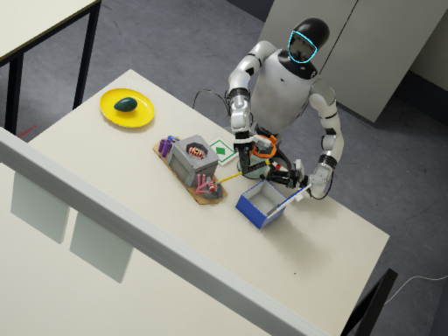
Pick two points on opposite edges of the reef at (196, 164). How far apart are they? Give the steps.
Actual size ≈ 15.8 cm
Edge pixels: (179, 180), (214, 150)
Apparent size = √((214 - 179)² + (180 - 150)²) = 46 px
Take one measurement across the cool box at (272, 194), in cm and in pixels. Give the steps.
Actual size ≈ 12.6 cm
Edge pixels: (262, 180), (283, 209)
Apparent size = √((283 - 262)² + (209 - 180)²) = 36 px
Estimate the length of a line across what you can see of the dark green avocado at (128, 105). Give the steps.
Actual size ≈ 8.5 cm
Edge pixels: (113, 105), (137, 105)
Apparent size = 137 - 113 = 24 px
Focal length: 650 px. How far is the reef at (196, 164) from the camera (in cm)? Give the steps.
Depth = focal length × actual size / apparent size = 650 × 15.8 / 46 = 223.3 cm
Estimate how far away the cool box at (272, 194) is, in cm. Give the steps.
Depth = focal length × actual size / apparent size = 650 × 12.6 / 36 = 227.5 cm
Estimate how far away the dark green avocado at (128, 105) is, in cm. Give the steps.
Depth = focal length × actual size / apparent size = 650 × 8.5 / 24 = 230.2 cm
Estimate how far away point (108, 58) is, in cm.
381.7
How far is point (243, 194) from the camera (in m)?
2.202
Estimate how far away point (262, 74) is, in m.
2.381
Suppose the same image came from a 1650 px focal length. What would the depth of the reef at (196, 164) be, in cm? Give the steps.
Depth = focal length × actual size / apparent size = 1650 × 15.8 / 46 = 566.7 cm
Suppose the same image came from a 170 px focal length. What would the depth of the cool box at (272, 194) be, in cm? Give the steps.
Depth = focal length × actual size / apparent size = 170 × 12.6 / 36 = 59.5 cm
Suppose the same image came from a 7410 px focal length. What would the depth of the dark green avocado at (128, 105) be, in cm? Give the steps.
Depth = focal length × actual size / apparent size = 7410 × 8.5 / 24 = 2624.4 cm
